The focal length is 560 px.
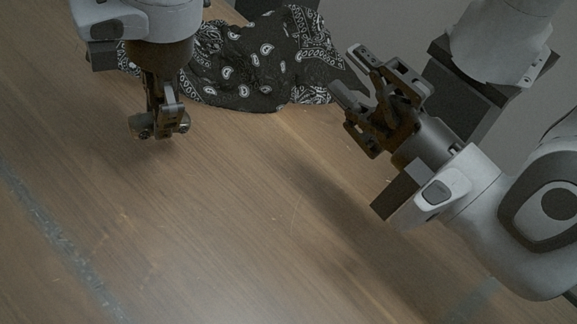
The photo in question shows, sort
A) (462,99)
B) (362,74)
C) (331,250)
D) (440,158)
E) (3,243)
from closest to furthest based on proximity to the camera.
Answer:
1. (440,158)
2. (3,243)
3. (331,250)
4. (462,99)
5. (362,74)

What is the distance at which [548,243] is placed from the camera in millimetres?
543

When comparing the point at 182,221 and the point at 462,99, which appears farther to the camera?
the point at 462,99

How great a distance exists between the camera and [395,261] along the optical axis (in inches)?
29.10

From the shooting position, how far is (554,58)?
41.74 inches

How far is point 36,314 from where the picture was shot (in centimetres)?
60.5

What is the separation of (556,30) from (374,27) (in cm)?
57.8

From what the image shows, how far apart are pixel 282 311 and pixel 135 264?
18.1 centimetres

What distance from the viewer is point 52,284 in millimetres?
628

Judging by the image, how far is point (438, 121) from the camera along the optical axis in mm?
624

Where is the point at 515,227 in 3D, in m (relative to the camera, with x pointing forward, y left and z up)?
(0.556, -0.224, -0.065)

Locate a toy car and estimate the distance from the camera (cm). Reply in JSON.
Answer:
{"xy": [143, 131], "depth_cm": 70.2}

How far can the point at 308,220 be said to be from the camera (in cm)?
75.1

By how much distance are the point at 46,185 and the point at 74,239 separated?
0.087 metres

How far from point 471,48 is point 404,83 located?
1.407 feet

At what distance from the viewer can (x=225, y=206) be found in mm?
738

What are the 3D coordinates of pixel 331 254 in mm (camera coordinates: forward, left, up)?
(726, -55, -120)

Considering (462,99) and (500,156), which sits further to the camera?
(500,156)
